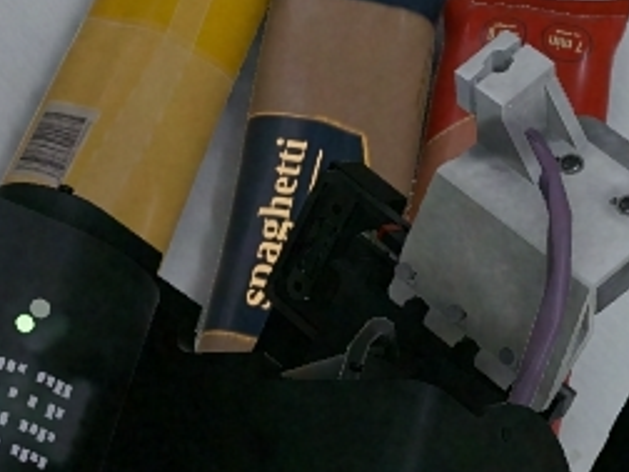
I want the one farther from the camera, the surface at (x=567, y=191) or the yellow pasta bag @ (x=165, y=68). Answer: The yellow pasta bag @ (x=165, y=68).
which of the surface at (x=560, y=141) and the surface at (x=268, y=103) does the camera see from farther away Answer: The surface at (x=268, y=103).
For this image, determine the depth of the surface at (x=121, y=78). Answer: 75.4 centimeters.
Depth of the surface at (x=240, y=73) from the viewer? Answer: 79.5 centimeters.
Compute the depth of the surface at (x=458, y=41) in camera coordinates. Answer: 76.8 centimeters.
